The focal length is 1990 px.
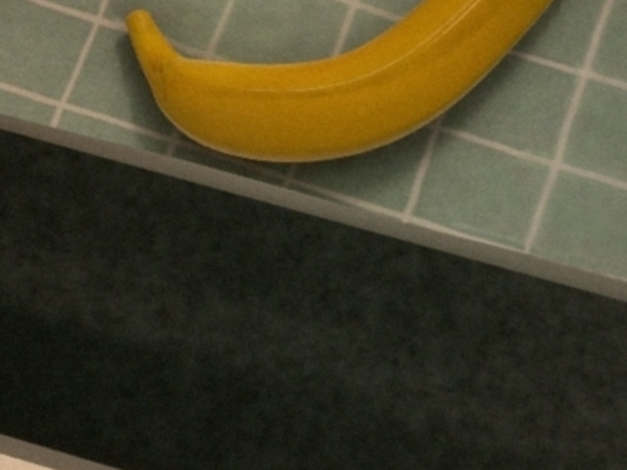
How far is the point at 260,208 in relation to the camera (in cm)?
155.4

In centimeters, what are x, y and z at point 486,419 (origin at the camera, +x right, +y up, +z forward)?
(13.0, -13.9, 149.9)

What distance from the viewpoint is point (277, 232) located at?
60.91 inches

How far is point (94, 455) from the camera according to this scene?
1410mm

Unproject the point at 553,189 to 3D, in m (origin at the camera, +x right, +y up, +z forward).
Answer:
(0.092, 0.017, 0.761)

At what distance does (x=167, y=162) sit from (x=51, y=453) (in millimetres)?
690

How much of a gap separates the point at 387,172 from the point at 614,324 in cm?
78.9

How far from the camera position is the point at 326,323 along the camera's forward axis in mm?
1523

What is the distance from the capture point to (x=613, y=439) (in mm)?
1493

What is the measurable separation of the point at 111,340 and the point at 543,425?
0.334 metres

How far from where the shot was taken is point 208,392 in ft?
4.943

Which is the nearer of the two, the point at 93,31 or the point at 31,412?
the point at 93,31

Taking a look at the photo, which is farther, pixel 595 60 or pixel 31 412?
pixel 31 412

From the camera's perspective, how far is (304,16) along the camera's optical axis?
785 millimetres

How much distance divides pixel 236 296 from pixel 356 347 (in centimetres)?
10.0

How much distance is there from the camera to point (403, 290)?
5.024ft
